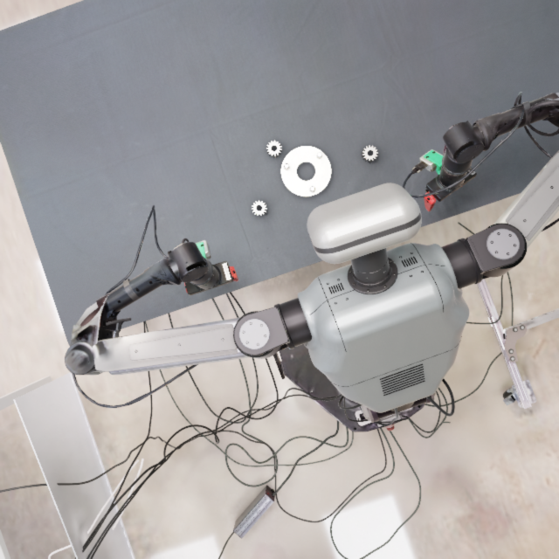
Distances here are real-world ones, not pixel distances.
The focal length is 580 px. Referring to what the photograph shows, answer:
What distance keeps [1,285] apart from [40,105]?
1.19 metres

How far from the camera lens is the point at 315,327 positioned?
1090mm

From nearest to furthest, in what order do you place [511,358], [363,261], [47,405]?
[363,261], [47,405], [511,358]

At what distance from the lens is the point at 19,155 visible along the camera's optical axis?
5.264 ft

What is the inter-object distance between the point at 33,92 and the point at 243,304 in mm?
1214

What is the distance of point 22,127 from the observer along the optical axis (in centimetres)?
160.2

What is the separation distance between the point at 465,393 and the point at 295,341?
63.32 inches

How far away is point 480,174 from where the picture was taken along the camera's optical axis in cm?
157.1

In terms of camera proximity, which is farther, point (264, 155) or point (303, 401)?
point (303, 401)

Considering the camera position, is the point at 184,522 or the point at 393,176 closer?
the point at 393,176

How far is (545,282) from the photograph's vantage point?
2.46 m

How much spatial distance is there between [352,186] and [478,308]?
3.821 ft

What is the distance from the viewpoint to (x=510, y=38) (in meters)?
1.56

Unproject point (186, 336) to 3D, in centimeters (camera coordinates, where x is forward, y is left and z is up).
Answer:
(112.2, 18.0, -11.1)

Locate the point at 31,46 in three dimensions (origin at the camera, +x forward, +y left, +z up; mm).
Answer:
(1595, 682, 641)

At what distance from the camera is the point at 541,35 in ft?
5.11

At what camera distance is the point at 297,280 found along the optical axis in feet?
8.17
